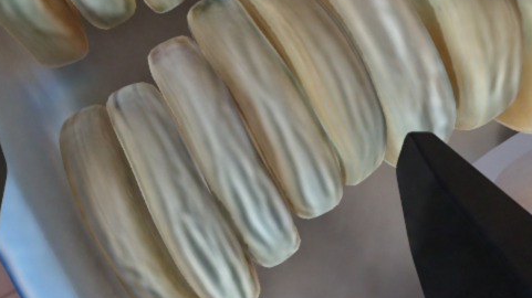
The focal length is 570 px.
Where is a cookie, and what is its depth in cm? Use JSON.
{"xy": [247, 173], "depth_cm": 19.5}
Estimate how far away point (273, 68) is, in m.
0.194
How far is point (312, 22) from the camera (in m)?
0.191
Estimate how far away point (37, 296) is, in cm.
17.9
